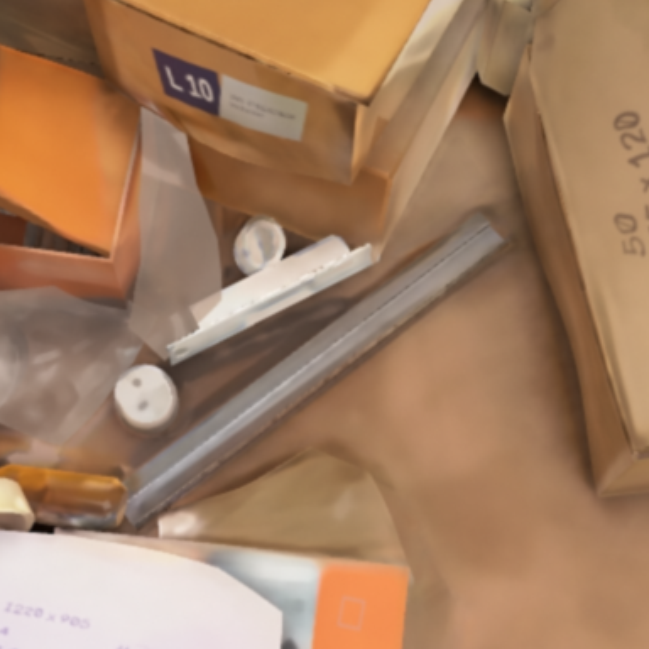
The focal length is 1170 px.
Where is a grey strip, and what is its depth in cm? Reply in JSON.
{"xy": [387, 311], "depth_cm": 65.6}
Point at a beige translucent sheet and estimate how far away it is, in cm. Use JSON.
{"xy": [325, 501], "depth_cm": 58.9}
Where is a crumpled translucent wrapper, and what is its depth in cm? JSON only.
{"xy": [36, 347], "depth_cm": 64.3}
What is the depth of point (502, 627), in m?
0.590
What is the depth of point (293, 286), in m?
0.648
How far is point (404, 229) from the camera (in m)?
0.677
